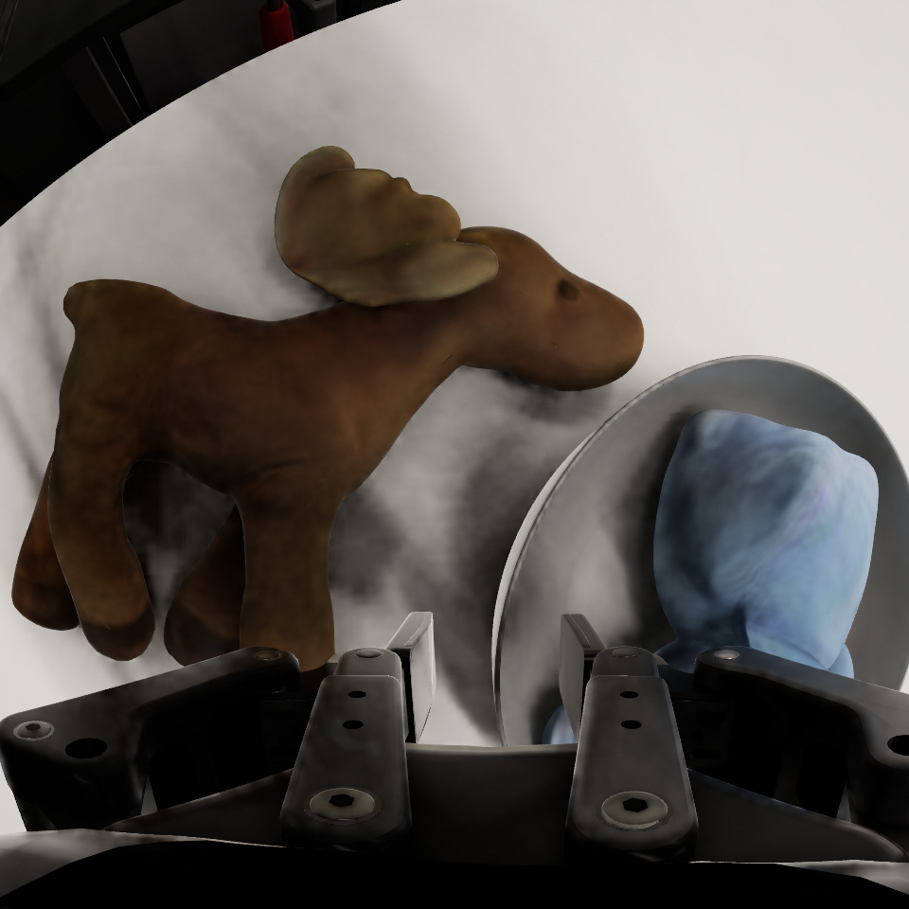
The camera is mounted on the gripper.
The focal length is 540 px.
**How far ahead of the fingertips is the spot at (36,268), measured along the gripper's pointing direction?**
6 millimetres along the approach axis.

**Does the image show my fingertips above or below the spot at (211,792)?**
In the image, the fingertips are above the spot at (211,792).

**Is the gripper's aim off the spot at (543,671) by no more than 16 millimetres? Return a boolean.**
False

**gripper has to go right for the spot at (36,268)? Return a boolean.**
False

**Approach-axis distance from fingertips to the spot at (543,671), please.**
42 millimetres.

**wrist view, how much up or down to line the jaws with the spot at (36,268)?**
You need 128 millimetres up.

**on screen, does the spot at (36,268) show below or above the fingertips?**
The spot at (36,268) appears above the fingertips in the image.

